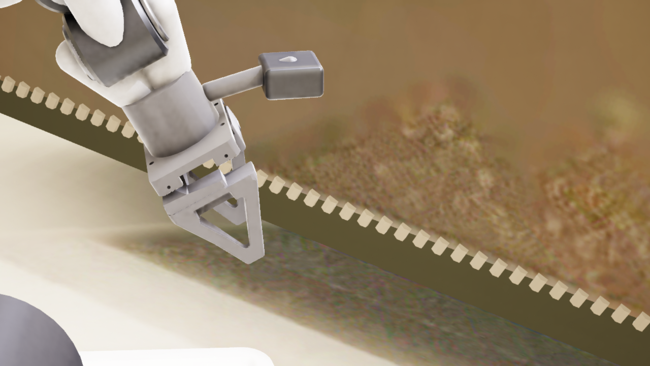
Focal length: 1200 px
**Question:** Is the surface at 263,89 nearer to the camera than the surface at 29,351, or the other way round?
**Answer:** The surface at 29,351, by the look of it.

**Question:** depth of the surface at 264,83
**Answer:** About 84.4 centimetres from the camera.

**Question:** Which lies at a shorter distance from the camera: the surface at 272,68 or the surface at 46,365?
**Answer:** The nearer one is the surface at 46,365.

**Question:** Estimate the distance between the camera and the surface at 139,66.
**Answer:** That's 78.8 centimetres.

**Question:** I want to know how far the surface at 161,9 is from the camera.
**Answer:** Close to 78.3 centimetres.

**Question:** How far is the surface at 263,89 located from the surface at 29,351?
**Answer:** About 52.5 centimetres, straight-line.

